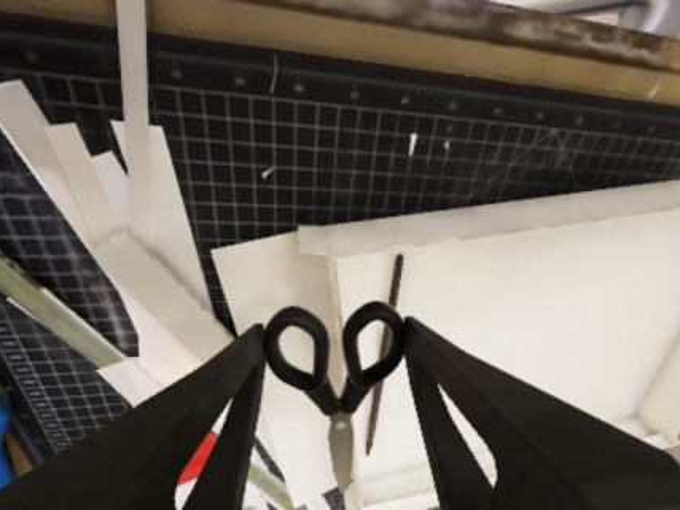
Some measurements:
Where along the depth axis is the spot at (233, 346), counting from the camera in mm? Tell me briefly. It's 88 mm away.
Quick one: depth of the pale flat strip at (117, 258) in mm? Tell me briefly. The depth is 150 mm.
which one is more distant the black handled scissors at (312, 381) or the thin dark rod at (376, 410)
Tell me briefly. The thin dark rod, I'd say.
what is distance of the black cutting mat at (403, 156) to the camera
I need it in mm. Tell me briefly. The depth is 154 mm.
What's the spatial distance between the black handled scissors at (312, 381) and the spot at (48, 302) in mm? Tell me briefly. Around 150 mm.
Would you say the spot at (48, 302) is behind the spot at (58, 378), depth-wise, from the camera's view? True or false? False
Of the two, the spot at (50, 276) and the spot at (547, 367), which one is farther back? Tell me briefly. Farther: the spot at (547, 367)
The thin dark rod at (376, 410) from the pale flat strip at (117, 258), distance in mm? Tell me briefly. I'd say 199 mm.
